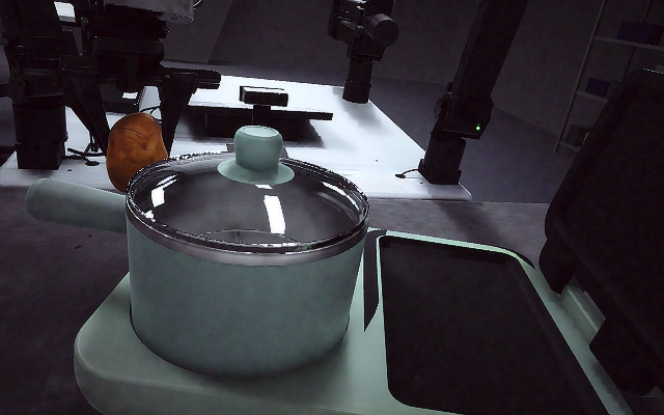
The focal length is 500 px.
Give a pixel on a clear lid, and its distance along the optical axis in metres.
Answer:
(198,198), 0.286 metres

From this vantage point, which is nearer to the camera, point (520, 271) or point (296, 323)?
point (296, 323)

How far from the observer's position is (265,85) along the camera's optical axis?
1.277m

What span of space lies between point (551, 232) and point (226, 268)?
1.124ft

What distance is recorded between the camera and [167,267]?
274 mm

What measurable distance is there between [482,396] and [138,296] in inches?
8.99

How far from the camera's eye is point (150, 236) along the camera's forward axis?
27.4 centimetres

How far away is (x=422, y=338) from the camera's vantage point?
37.3 cm

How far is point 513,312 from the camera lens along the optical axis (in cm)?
42.4

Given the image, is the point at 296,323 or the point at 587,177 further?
the point at 587,177

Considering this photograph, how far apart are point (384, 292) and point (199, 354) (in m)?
0.178

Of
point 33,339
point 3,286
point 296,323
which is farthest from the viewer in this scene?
point 3,286

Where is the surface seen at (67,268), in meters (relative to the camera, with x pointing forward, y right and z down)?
(0.475, -0.251, 0.058)

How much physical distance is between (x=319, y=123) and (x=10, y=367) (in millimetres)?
775

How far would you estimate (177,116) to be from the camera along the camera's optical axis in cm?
46.4

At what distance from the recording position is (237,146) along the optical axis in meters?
0.309

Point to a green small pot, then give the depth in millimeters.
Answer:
(204, 311), 278 millimeters

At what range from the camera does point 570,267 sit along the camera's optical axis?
42.6cm

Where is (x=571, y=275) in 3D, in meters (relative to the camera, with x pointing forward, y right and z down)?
(0.429, 0.205, 0.058)
